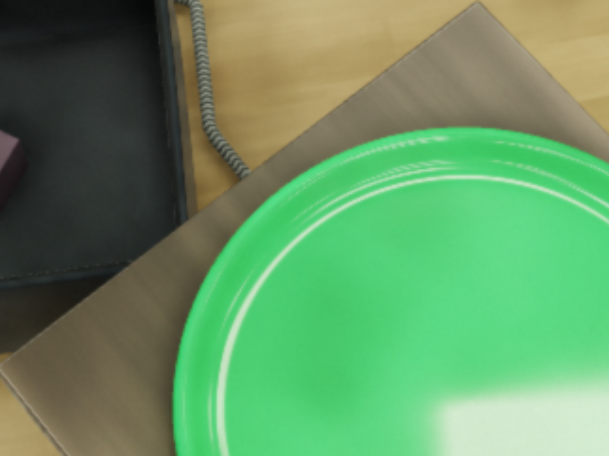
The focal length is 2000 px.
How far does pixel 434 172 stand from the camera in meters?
0.626

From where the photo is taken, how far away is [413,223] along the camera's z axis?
0.619m

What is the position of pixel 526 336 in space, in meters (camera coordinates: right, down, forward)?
(0.067, 0.033, 0.602)

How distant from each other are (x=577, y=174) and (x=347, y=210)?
0.072m

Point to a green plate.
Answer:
(557, 315)

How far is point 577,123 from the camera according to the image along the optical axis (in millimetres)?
637

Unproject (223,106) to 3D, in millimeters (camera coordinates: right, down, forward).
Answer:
(-32, -49, 802)

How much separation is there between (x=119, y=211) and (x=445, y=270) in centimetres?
19.9

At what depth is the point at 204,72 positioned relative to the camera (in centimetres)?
80.1

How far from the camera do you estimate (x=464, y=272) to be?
0.611 metres

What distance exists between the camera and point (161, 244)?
0.626 metres

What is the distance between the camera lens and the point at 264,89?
0.805 meters

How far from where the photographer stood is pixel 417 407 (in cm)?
59.4

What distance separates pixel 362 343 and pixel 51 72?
247 millimetres
